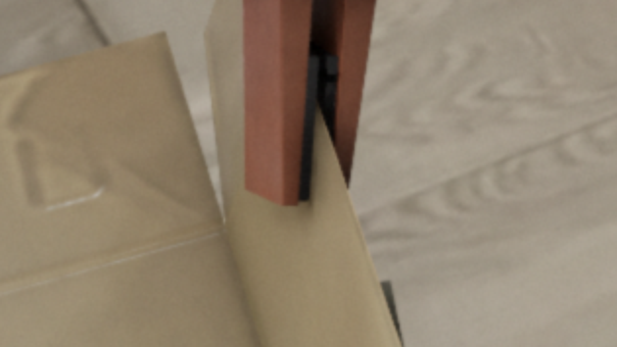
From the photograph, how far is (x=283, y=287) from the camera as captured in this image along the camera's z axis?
788mm

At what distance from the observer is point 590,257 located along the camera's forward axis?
1.906 m

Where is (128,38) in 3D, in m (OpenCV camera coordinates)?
(-0.115, -0.087, 2.022)

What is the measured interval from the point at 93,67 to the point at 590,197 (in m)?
1.094

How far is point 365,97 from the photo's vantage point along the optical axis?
1989mm

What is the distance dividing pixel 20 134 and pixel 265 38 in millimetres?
114

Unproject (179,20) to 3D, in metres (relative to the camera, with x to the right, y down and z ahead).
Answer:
(-0.083, -0.098, 2.032)

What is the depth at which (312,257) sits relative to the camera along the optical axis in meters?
0.769

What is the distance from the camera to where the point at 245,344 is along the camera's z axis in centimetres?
80.4

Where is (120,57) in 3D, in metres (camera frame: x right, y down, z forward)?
(-0.052, -0.032, 0.869)

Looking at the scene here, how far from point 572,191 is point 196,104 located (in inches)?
9.58

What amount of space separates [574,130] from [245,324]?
1.179 m

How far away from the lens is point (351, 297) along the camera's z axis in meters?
0.745

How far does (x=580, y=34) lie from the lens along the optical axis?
79.63 inches

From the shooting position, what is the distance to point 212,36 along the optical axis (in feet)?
2.838

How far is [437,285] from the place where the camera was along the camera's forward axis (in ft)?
6.212
